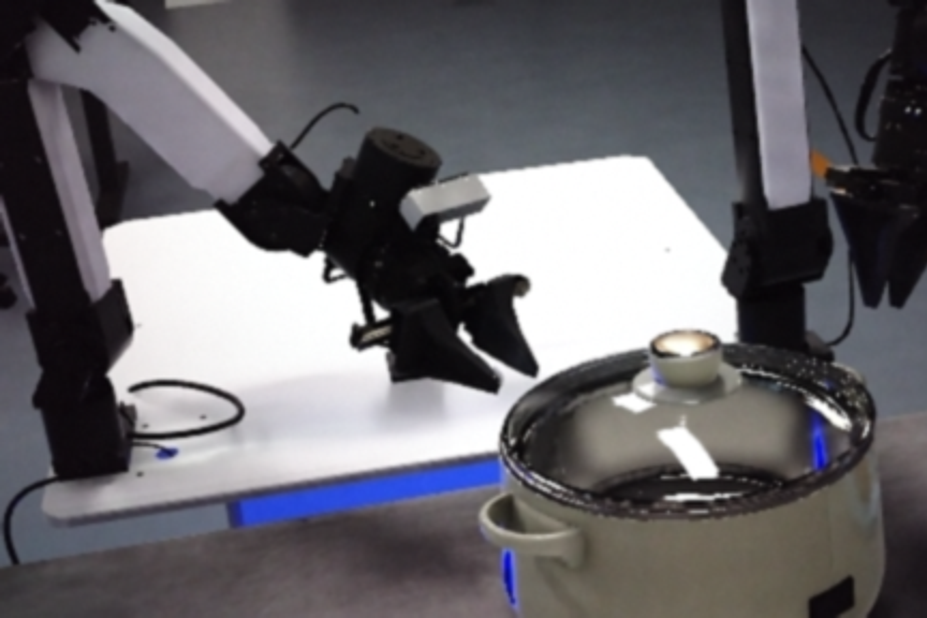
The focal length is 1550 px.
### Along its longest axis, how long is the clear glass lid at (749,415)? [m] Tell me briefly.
It's about 0.234 m long.

